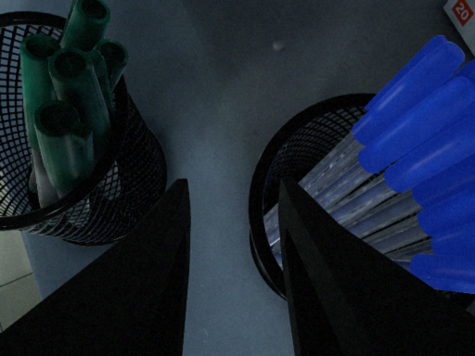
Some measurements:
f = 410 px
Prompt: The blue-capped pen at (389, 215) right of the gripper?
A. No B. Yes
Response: B. Yes

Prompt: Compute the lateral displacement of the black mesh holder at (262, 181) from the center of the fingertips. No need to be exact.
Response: right 0.01 meters

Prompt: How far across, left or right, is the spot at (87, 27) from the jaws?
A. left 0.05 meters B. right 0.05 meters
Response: A. left 0.05 meters

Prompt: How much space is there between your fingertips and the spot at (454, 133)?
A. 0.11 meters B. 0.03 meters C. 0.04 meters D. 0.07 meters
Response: D. 0.07 meters

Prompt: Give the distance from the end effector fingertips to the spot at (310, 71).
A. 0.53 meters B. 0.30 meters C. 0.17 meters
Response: C. 0.17 meters

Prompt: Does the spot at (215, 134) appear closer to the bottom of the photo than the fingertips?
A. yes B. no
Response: B. no

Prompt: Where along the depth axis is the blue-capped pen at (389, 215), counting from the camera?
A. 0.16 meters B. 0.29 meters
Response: A. 0.16 meters

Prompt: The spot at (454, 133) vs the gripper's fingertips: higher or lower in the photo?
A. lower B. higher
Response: B. higher

